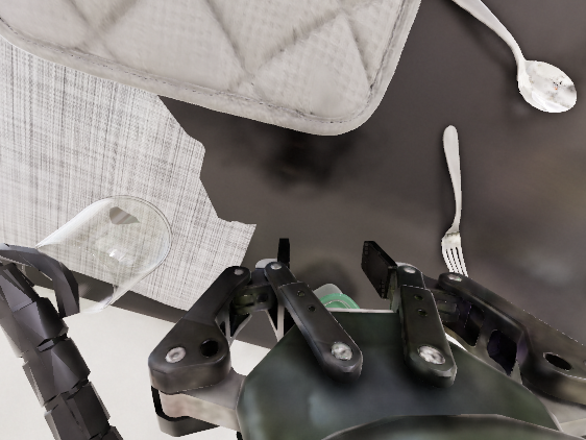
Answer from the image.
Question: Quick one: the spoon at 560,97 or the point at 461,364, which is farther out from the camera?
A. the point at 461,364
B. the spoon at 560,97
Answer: B

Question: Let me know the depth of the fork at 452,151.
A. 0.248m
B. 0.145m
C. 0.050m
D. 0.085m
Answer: A

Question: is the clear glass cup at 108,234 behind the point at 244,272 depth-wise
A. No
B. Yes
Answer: B

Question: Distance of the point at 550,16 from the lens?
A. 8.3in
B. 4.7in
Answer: A

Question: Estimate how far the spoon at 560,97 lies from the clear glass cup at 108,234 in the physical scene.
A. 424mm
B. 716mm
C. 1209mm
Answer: A

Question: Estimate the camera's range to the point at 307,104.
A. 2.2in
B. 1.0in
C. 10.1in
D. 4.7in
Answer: D

